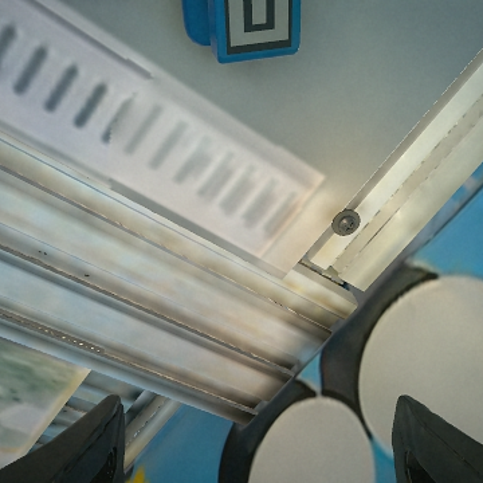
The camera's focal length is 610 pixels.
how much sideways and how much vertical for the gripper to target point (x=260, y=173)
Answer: right: 0.004 m, then up: 0.032 m
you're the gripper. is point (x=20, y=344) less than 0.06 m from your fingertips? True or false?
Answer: false
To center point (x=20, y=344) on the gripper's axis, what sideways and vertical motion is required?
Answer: left: 0.097 m, then down: 0.041 m
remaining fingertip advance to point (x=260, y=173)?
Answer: 0.106 m
